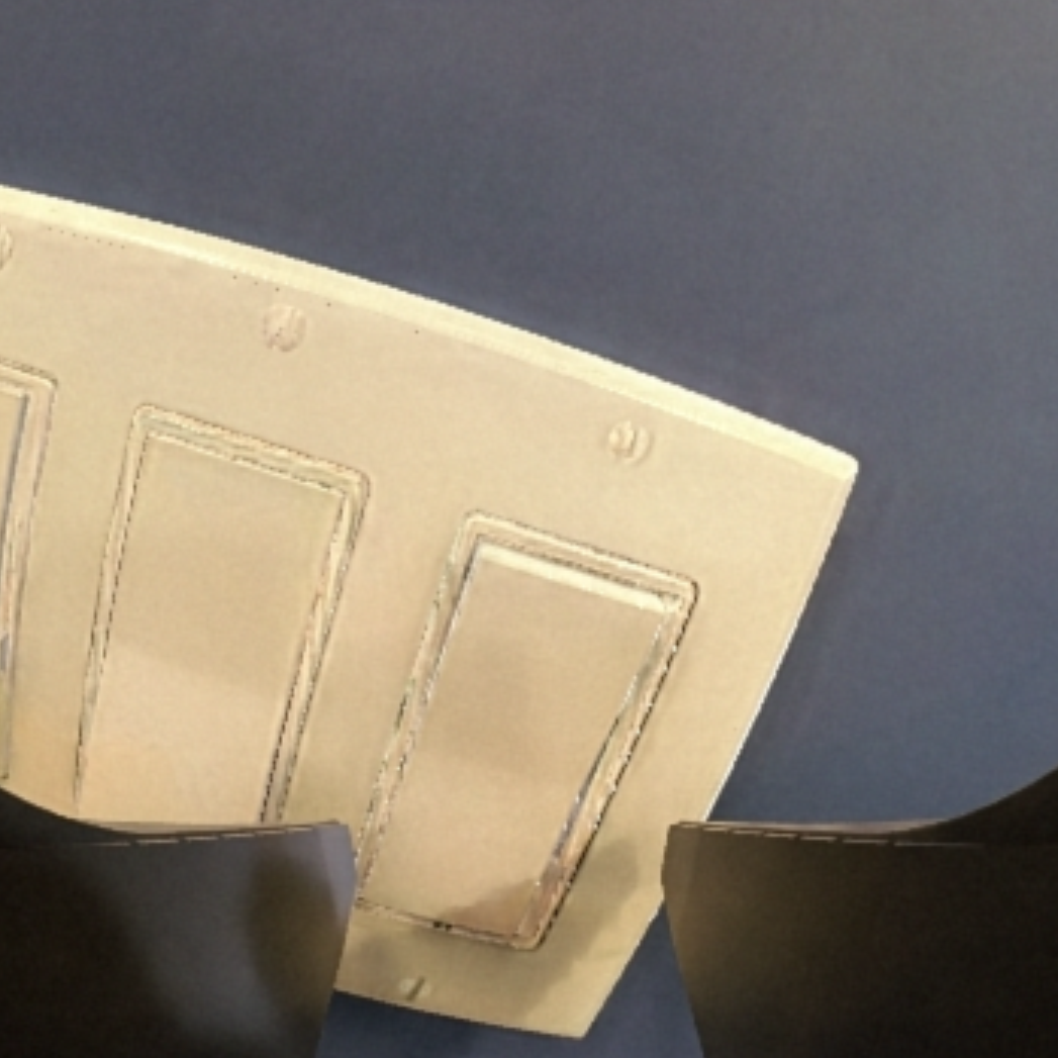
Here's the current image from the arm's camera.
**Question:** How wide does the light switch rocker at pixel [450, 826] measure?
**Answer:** The light switch rocker at pixel [450, 826] has a width of 2.5 centimetres.

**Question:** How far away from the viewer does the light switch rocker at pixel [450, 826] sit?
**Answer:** The light switch rocker at pixel [450, 826] appears at a camera distance of 10.9 centimetres.

